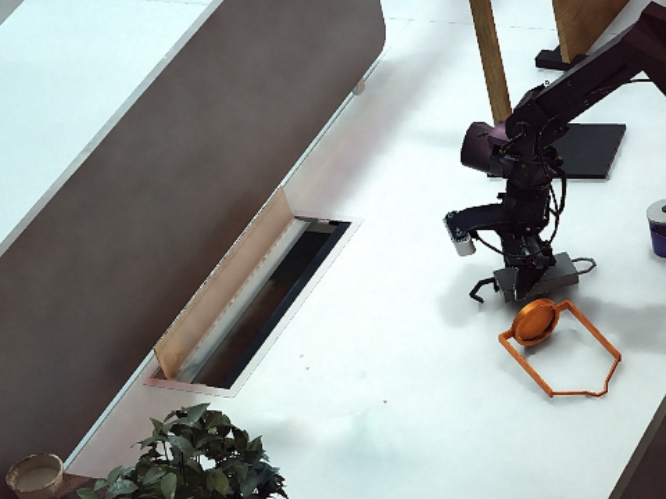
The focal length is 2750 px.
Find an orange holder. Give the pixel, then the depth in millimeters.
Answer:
(539, 313), 3475 millimeters

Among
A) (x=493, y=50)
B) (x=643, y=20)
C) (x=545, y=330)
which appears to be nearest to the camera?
(x=643, y=20)

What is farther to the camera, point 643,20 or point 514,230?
point 514,230

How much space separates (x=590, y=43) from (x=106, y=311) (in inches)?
36.87

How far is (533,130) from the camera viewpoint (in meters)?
3.424

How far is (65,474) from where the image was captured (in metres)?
3.323

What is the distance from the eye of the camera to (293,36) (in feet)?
12.705

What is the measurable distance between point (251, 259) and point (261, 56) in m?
0.284

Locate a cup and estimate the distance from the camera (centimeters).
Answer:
[32,484], 331.2 centimeters

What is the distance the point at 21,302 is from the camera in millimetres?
3335

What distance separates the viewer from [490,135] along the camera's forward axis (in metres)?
3.480

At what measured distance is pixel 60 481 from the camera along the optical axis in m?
3.298

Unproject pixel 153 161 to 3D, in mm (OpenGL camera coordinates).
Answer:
(-234, 115, -3572)

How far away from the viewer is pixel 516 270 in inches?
138.66

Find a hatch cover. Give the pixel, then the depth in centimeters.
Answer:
(196,347), 364.8 centimeters

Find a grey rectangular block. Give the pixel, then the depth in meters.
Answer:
[562,277], 3.570 meters

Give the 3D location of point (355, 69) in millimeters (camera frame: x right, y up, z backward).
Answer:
(34, 265, -4055)

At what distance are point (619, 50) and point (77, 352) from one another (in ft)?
2.555

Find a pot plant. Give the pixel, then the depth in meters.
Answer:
[169, 476], 2.983 meters

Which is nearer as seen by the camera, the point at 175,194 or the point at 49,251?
the point at 49,251

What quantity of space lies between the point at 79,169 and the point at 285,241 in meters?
0.474

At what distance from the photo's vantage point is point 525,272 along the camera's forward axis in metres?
3.543
